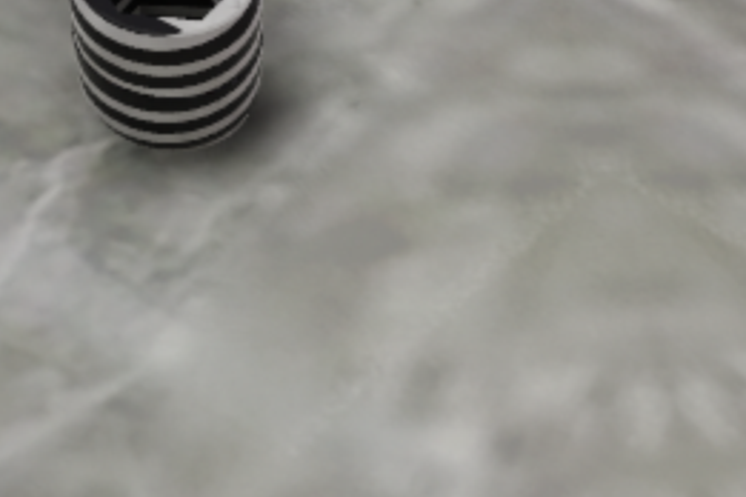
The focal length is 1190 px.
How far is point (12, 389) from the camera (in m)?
0.134
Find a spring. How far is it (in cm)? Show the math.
Position in the image: (144, 72)
Opposite edges: (74, 44), (262, 44)
Size in the image = 262 − 74 = 188 px
Actual size ≈ 2.2 cm
Distance = focal length × actual size / size in the image = 1190 × 2.2 / 188 = 13.9 cm
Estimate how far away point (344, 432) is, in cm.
14.0
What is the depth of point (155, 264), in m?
0.146
